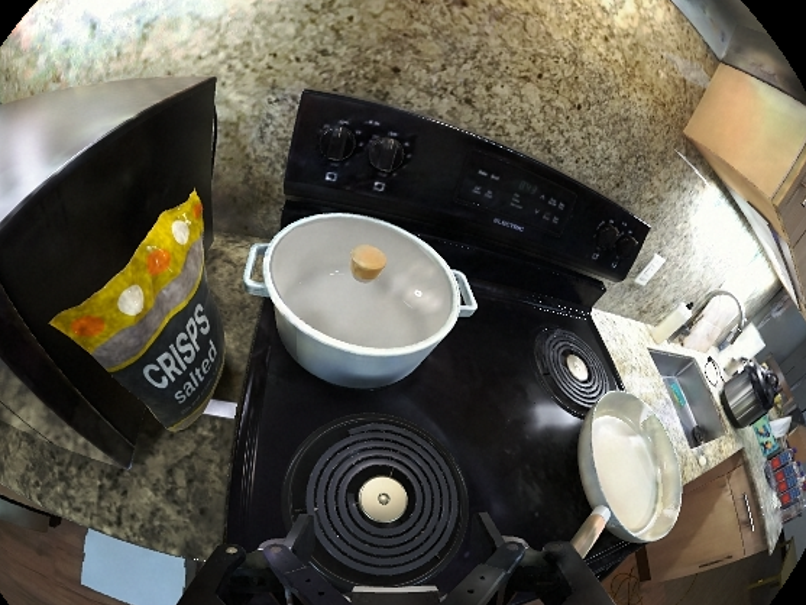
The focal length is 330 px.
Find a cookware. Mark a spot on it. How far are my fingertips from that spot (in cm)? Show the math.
Where the fingertips would meet: pixel (393, 520), depth ≈ 16.4 cm
Cookware: pixel (411, 290), depth ≈ 39.7 cm
Forward = object depth − fingertip depth = 39.7 − 16.4 = 23.3 cm
Right of the fingertips ≈ 2.5 cm
Down from the fingertips ≈ -15.1 cm
Straight-line distance = √(forward² + right² + down²) = √(23.3² + 2.5² + (-15.1)²) = 27.9 cm
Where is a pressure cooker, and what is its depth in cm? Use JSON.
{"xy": [737, 398], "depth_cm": 78.8}
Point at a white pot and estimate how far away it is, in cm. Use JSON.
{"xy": [297, 345], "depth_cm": 36.5}
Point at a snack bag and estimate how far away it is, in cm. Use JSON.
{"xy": [136, 319], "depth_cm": 20.3}
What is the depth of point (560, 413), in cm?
50.6
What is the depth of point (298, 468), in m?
0.336
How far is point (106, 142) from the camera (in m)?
0.178
